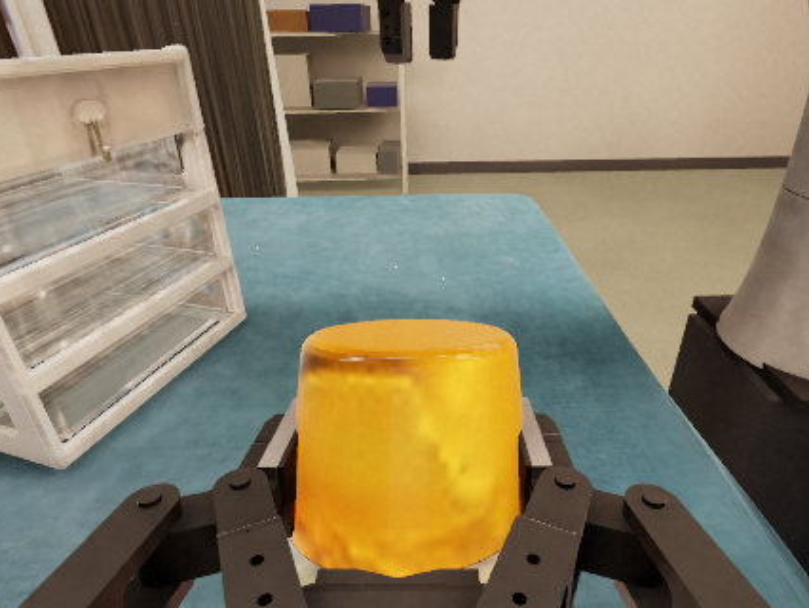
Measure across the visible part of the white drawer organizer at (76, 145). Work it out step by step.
Physical size ≈ 26.5 cm
Edge pixels: (95, 53), (95, 442)
Apparent size = 442 - 53 = 389 px
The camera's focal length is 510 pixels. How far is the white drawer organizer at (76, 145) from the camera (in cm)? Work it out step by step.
Distance = focal length * physical size / apparent size = 510 * 26.5 / 389 = 34.7 cm
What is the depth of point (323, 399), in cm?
12.9
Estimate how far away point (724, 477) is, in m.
0.336
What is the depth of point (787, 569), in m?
0.280
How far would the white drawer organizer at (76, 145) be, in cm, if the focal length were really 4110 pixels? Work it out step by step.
Distance = focal length * physical size / apparent size = 4110 * 26.5 / 389 = 280.0 cm
